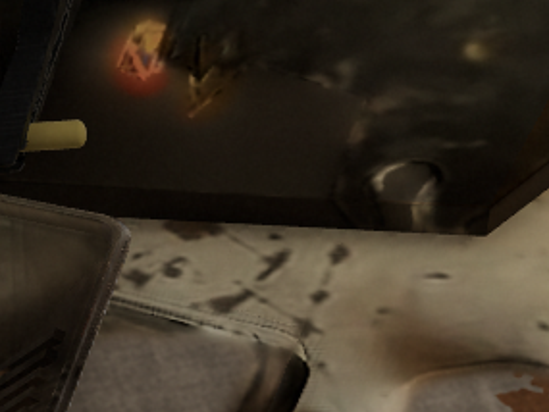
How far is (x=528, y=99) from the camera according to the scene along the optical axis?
1.34 metres

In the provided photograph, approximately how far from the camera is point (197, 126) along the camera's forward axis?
132.4 centimetres

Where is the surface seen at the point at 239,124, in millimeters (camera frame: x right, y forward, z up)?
(-12, 1326, 28)

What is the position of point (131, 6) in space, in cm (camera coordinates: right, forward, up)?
(-4.9, 135.7, 6.9)

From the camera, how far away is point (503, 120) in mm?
1336

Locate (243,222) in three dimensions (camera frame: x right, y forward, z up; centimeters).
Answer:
(-1.0, 131.7, -0.5)

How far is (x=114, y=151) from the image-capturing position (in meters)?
1.31

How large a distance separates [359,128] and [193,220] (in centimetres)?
6.5

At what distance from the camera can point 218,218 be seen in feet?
4.32

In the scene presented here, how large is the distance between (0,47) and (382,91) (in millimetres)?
130

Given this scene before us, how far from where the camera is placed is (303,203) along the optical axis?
1309 millimetres

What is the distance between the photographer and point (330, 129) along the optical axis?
4.355 feet

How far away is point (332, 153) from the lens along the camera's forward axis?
1.32 metres

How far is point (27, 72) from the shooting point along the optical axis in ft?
3.67

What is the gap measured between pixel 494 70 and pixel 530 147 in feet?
0.12
